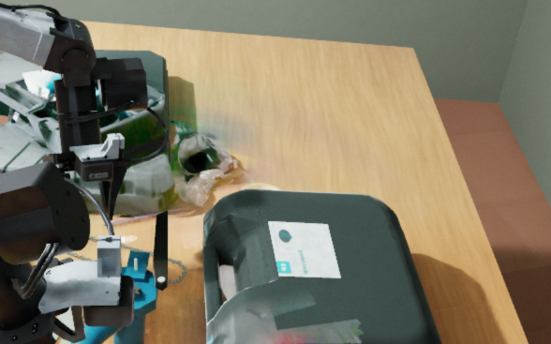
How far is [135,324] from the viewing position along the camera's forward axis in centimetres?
126.5

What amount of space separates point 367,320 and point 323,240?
167mm

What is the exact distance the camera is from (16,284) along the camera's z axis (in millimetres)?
739

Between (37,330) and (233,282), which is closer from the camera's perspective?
(37,330)

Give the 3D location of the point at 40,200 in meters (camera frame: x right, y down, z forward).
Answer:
(-0.178, 0.021, 0.699)

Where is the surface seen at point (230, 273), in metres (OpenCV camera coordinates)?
(-0.066, 0.147, 1.338)

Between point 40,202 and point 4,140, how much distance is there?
0.930m

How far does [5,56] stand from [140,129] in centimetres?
41.9

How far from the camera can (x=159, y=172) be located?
1.554 metres

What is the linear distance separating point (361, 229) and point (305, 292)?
0.176 meters

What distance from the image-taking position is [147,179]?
1539 millimetres

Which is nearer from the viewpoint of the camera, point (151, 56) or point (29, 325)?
point (29, 325)

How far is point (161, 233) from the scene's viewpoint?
134.8cm

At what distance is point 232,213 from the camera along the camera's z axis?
4.443 feet

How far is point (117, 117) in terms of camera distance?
5.105 ft

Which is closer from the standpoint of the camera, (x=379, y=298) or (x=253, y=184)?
(x=379, y=298)

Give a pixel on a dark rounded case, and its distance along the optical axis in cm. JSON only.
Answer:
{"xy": [317, 326], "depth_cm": 116.5}

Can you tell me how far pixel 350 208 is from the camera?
1394 mm
